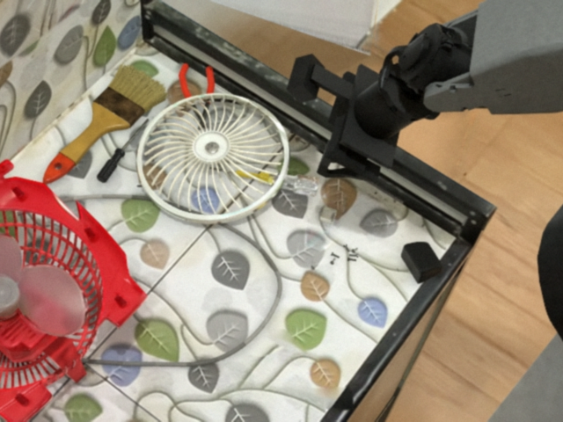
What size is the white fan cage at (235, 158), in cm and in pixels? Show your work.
Physical span ≈ 19.3 cm
Edge pixels: (135, 158), (290, 158)
Span in pixels = 290 − 135 = 155 px
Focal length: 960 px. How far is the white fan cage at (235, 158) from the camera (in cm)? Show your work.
Depth = focal length × physical span ÷ span in pixels = 960 × 19.3 ÷ 155 = 119.5 cm
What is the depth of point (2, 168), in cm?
106.6
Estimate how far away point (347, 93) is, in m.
1.002
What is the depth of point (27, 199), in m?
1.055
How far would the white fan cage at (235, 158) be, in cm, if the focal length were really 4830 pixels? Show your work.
Depth = focal length × physical span ÷ span in pixels = 4830 × 19.3 ÷ 155 = 601.4 cm
